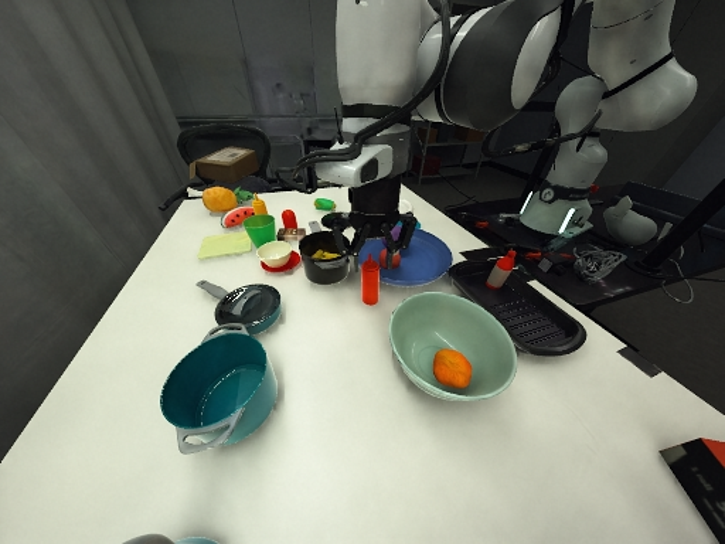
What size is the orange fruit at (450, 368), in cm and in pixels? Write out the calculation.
True size ≈ 5.1 cm
Opposite edges: (433, 368), (471, 368)
Apparent size = 471 - 433 = 38 px
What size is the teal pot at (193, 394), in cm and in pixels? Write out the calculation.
True size ≈ 13.0 cm
Opposite edges: (198, 345), (240, 440)
Apparent size = √((240 - 198)² + (440 - 345)²) = 104 px
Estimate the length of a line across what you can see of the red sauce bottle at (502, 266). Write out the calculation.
True size ≈ 9.6 cm
Opposite edges: (490, 288), (513, 250)
Apparent size = √((513 - 490)² + (288 - 250)²) = 44 px
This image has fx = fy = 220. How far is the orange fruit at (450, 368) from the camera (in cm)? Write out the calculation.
Distance from the camera = focal length × true size / apparent size = 220 × 5.1 / 38 = 29.5 cm
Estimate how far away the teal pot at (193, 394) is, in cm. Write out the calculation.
Distance from the camera = focal length × true size / apparent size = 220 × 13.0 / 104 = 27.5 cm
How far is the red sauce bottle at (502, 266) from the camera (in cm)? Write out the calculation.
Distance from the camera = focal length × true size / apparent size = 220 × 9.6 / 44 = 48.0 cm
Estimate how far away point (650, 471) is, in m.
0.271
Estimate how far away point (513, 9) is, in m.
0.188
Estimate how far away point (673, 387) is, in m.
0.350
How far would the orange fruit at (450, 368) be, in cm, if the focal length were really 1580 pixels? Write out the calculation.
Distance from the camera = focal length × true size / apparent size = 1580 × 5.1 / 38 = 212.1 cm
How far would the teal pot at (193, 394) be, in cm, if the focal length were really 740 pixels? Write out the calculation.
Distance from the camera = focal length × true size / apparent size = 740 × 13.0 / 104 = 92.5 cm
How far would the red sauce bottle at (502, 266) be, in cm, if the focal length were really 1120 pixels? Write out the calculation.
Distance from the camera = focal length × true size / apparent size = 1120 × 9.6 / 44 = 244.4 cm
